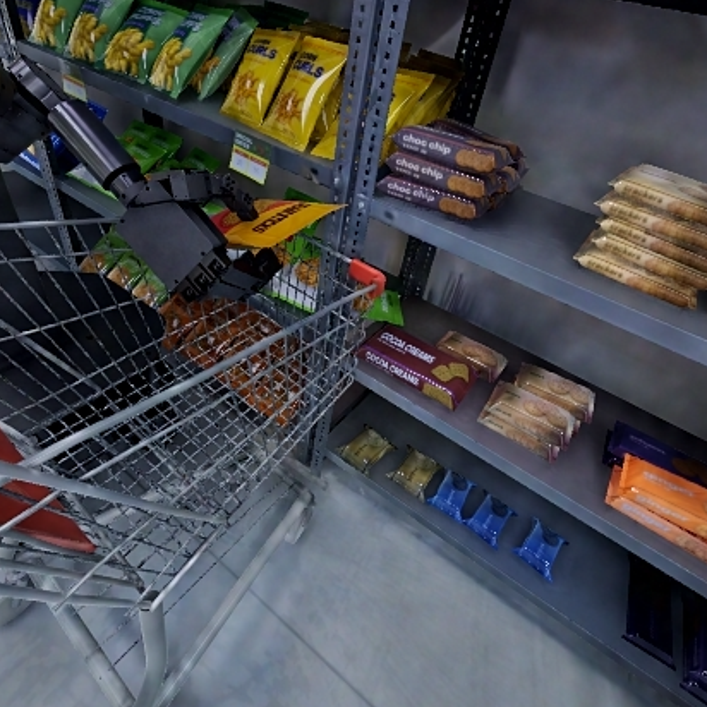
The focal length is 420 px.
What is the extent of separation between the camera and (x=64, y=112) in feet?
1.549

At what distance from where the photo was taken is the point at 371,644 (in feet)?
3.167

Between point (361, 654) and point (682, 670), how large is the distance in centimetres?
68.5

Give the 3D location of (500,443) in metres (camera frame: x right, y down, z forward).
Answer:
(0.300, 0.176, 0.827)

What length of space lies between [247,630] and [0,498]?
713 mm

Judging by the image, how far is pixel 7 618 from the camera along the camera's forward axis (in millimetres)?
908

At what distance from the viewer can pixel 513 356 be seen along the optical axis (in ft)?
3.454

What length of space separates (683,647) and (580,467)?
511 mm

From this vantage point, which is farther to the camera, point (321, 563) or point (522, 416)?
point (321, 563)

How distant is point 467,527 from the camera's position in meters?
1.061

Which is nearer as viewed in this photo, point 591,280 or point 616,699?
point 591,280

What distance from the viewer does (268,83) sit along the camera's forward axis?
2.701 ft

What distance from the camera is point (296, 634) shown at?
37.94 inches

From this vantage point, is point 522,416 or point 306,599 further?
point 306,599

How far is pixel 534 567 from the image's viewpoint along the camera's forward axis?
984 millimetres

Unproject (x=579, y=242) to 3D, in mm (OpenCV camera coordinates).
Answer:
(404, -199, 706)

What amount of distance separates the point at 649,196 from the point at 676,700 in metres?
1.014
